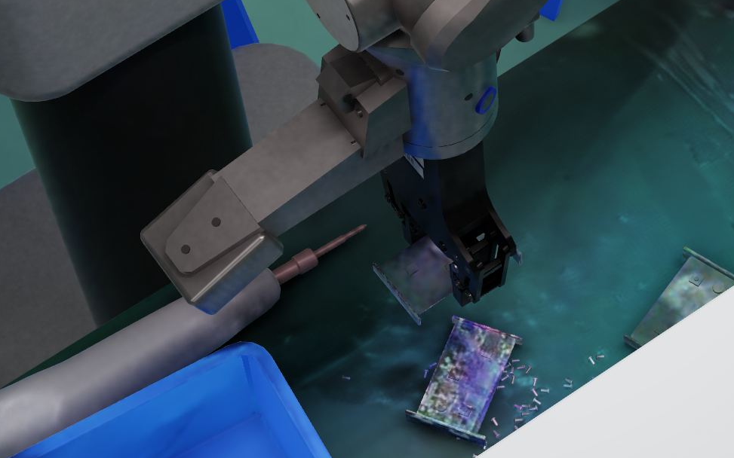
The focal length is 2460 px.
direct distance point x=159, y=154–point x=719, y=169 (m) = 0.3
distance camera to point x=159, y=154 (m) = 1.4
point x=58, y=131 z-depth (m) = 1.4
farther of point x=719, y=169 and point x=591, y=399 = point x=719, y=169
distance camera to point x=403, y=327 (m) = 1.3
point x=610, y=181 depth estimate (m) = 1.4
